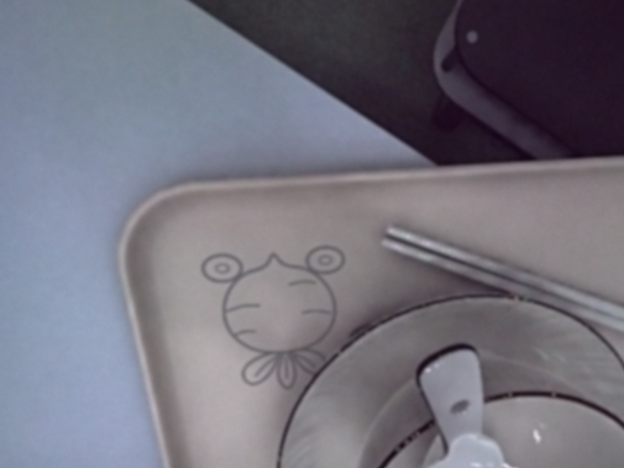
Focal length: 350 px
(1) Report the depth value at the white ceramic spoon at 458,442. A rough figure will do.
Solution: 14 centimetres
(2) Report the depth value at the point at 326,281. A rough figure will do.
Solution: 18 centimetres
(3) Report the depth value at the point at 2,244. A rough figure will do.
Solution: 19 centimetres
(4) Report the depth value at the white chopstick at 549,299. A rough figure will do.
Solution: 16 centimetres
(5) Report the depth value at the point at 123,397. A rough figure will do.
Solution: 19 centimetres
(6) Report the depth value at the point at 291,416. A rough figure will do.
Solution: 15 centimetres
